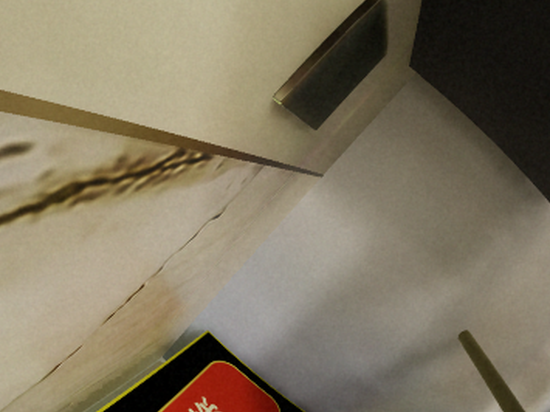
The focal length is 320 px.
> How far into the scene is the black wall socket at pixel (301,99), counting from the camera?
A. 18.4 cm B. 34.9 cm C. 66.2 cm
A
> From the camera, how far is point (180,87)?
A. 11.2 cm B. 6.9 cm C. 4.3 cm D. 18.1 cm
A
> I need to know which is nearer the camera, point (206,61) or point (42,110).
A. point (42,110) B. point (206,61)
A
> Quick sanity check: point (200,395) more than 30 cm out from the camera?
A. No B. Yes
B
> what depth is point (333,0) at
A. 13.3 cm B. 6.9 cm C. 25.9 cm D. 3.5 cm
A
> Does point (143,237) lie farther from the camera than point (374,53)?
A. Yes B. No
B
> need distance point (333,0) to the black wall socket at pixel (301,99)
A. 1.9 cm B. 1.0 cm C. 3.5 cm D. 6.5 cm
D
